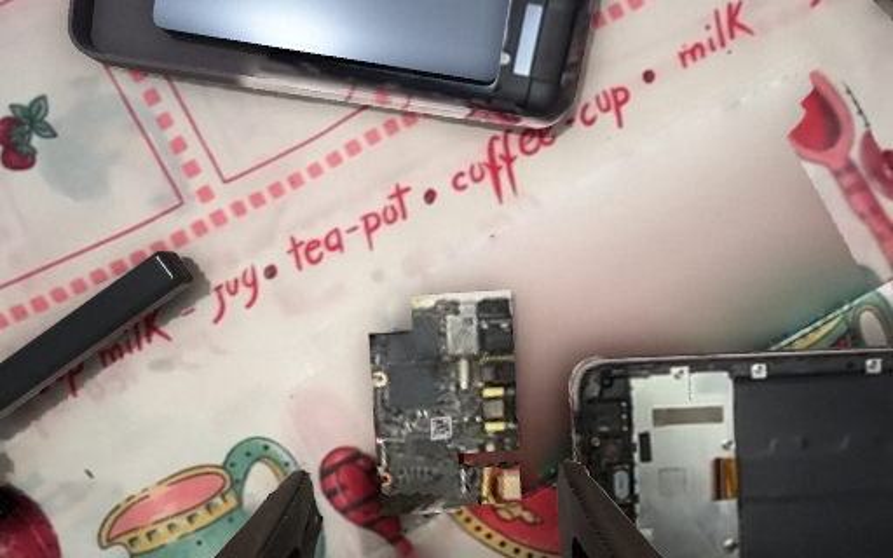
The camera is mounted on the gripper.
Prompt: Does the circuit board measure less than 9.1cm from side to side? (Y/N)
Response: Y

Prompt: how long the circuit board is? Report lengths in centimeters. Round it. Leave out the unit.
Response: 6

